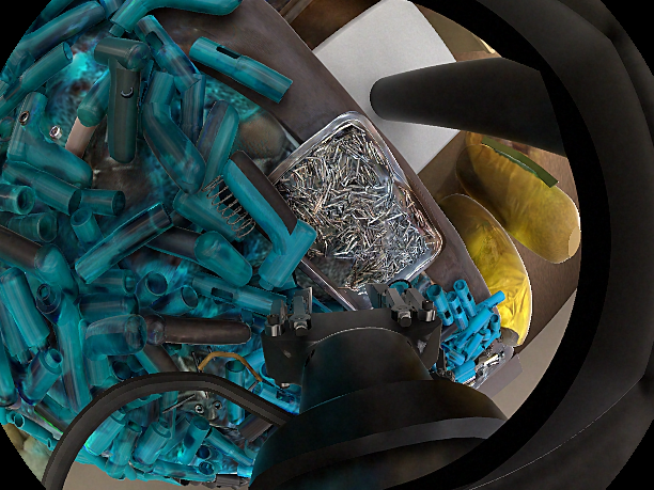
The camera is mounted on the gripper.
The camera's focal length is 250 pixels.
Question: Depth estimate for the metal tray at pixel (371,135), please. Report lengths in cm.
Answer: approximately 26.9 cm

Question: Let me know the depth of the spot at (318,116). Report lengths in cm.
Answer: approximately 27.3 cm

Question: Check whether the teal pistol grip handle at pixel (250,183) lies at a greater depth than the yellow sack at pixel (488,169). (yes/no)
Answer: no

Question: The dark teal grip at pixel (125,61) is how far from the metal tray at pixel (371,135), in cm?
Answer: approximately 27.3 cm

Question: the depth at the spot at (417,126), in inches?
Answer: approximately 26.0 in

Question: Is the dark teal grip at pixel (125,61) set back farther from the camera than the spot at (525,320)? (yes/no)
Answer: no

